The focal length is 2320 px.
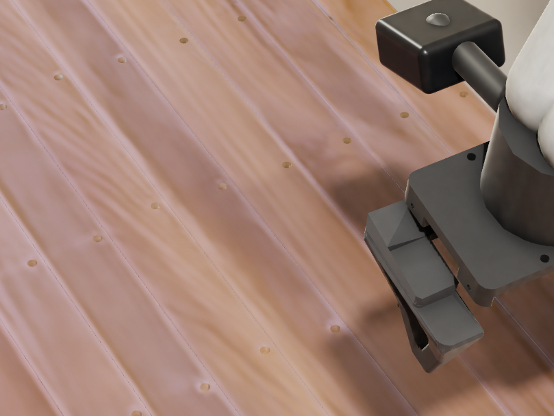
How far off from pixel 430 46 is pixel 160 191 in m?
0.358

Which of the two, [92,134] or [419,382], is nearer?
[419,382]

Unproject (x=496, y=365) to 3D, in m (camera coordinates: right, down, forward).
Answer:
(0.114, 0.082, 1.205)

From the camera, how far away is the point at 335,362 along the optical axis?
120.8cm

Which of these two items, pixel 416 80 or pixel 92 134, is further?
pixel 92 134

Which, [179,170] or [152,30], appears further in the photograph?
[152,30]

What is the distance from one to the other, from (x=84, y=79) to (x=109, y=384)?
244 millimetres

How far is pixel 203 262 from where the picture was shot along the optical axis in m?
1.262

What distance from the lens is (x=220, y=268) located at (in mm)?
1259

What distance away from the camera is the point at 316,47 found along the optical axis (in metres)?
1.392

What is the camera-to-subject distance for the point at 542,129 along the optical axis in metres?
0.906

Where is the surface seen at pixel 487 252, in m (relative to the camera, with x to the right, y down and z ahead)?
(0.085, 0.018, 0.938)

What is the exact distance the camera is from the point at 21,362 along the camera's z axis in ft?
3.975

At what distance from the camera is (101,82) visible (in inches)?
54.01

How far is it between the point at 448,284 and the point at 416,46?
10.3cm

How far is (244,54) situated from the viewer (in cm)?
138.8

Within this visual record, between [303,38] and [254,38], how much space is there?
0.097ft
